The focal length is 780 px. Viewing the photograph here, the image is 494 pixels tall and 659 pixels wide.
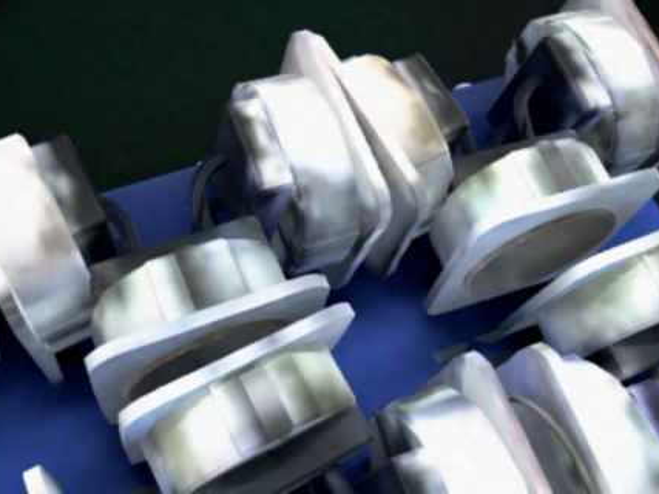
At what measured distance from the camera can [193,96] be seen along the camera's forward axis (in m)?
0.285

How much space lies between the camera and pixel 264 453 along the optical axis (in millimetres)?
146

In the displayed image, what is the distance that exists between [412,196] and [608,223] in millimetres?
54

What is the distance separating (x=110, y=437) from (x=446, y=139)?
0.104 m

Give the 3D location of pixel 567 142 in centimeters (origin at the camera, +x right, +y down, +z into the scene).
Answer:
(5.3, -2.3, 17.7)

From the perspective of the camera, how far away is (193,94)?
28.6 centimetres

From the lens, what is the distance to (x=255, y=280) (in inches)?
5.95

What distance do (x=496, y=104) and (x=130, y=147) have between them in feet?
0.419

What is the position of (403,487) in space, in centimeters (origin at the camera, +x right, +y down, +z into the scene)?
(1.3, 4.4, 14.1)

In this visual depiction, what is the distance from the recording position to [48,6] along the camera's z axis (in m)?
0.291

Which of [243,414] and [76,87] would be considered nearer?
[243,414]

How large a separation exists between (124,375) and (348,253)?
62 mm

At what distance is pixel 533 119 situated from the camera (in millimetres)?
208

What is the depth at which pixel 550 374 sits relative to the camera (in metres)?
0.153

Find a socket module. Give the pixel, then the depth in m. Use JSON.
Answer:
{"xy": [584, 167], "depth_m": 0.174}

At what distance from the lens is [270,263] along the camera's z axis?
0.158m

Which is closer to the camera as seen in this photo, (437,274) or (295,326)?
(295,326)

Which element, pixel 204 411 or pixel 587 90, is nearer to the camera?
pixel 204 411
